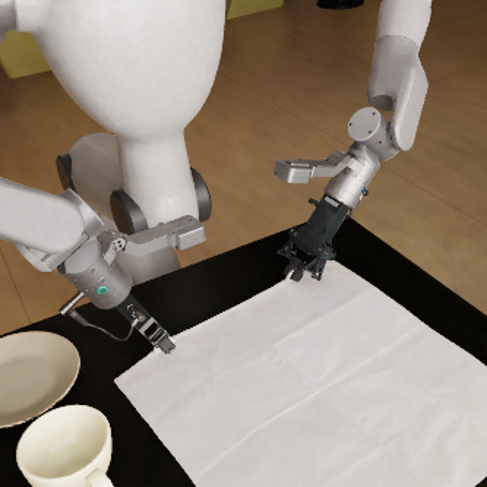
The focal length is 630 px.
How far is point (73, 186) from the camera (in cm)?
131.5
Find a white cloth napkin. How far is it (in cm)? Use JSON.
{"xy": [300, 430], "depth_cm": 76.8}
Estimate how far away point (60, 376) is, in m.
0.868
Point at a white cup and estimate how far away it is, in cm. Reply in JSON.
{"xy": [59, 455], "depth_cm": 75.4}
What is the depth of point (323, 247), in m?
0.985
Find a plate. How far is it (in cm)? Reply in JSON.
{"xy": [25, 372], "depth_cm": 88.4}
